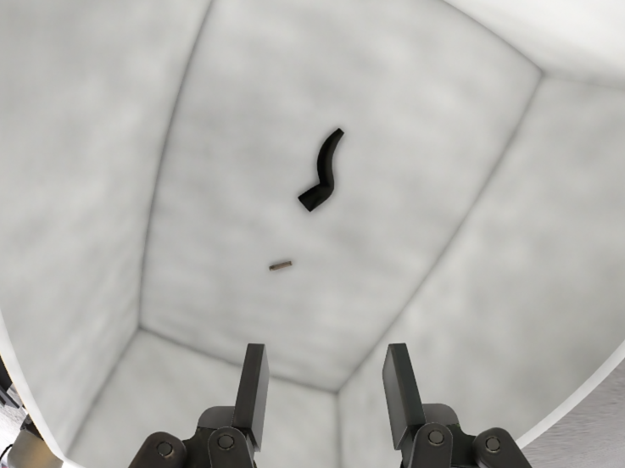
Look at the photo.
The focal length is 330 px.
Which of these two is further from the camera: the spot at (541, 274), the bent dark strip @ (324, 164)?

The bent dark strip @ (324, 164).

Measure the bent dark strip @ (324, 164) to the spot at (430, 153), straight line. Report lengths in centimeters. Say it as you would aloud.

Thirteen centimetres.

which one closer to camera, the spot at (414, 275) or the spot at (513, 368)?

The spot at (513, 368).

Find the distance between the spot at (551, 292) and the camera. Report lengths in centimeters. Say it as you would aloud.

Twenty-five centimetres.

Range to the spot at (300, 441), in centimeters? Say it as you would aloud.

Forty-nine centimetres.

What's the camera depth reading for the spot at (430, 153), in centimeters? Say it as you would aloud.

Thirty-nine centimetres.

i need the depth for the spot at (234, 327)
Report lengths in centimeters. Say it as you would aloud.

Fifty-three centimetres.

